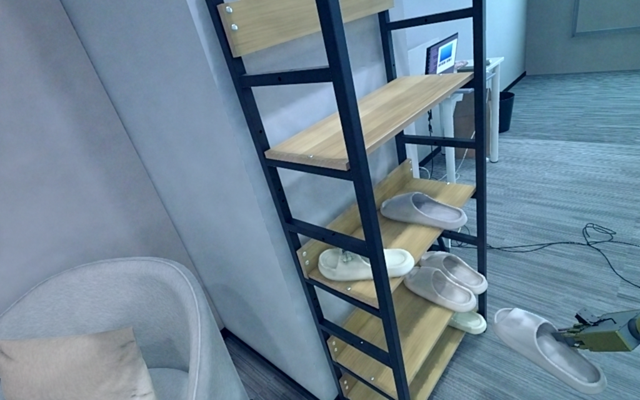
Work out how far the slipper at (508,324) is from the camera's viewpoint.
Answer:
About 3 ft from the camera.
Pixel (161,184) or the desk at (494,102): which one is nearer the camera?
Answer:
I'd say pixel (161,184).
Guess how far the laptop at (442,59) is from the lens.
Answer:
Somewhere near 6 ft.
